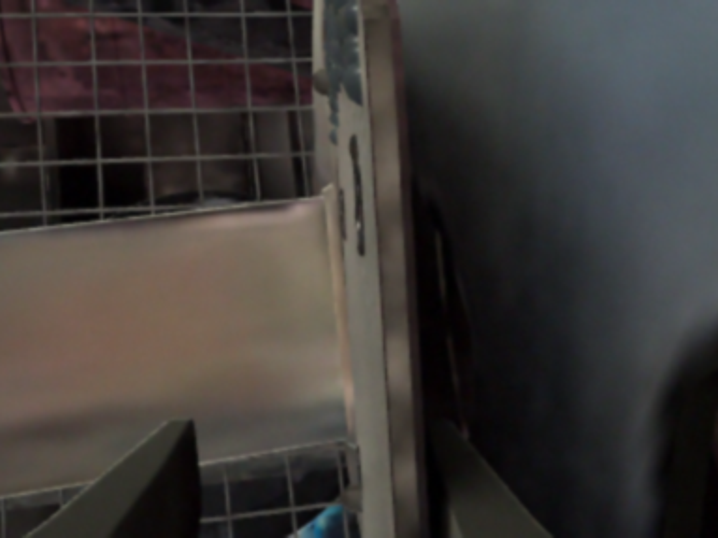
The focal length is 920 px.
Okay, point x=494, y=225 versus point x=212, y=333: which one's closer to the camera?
Point x=494, y=225.
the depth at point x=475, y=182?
6.0 inches.
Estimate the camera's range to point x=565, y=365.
5.0 inches.
